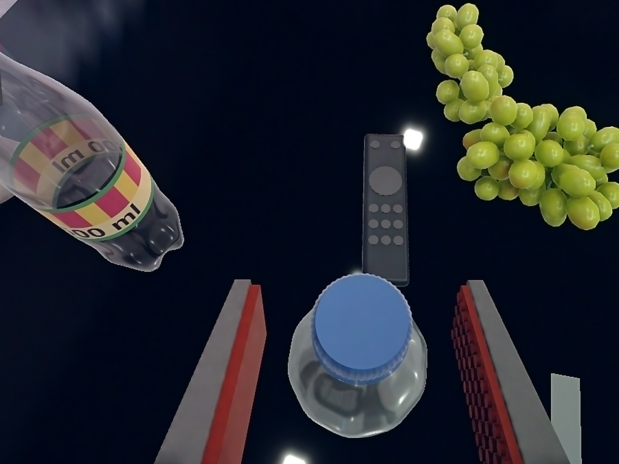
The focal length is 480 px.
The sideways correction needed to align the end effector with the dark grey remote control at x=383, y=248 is twenty-three millimetres right.
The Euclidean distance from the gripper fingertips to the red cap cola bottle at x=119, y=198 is one hundred ninety-seven millimetres.
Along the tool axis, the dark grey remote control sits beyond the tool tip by one hundred ninety-five millimetres.
